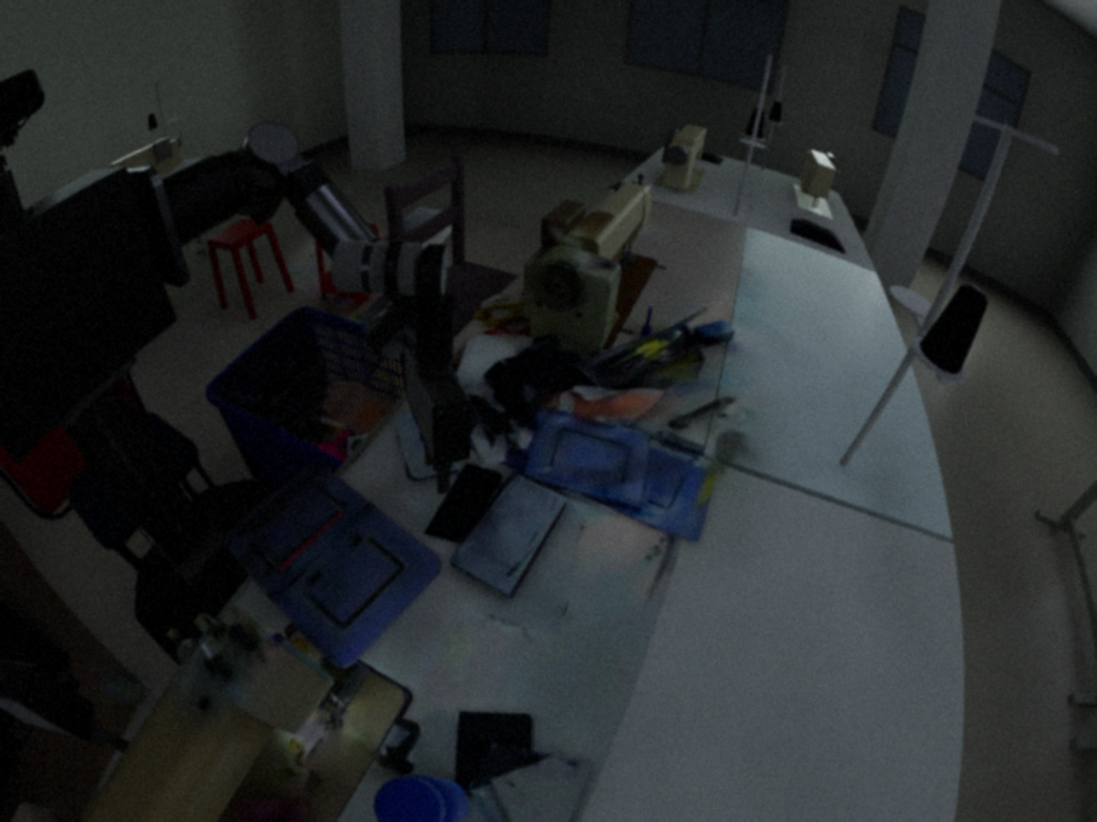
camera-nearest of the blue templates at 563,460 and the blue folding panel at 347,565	the blue folding panel
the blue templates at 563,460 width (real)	7.2 in
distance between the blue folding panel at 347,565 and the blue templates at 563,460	14.0 in
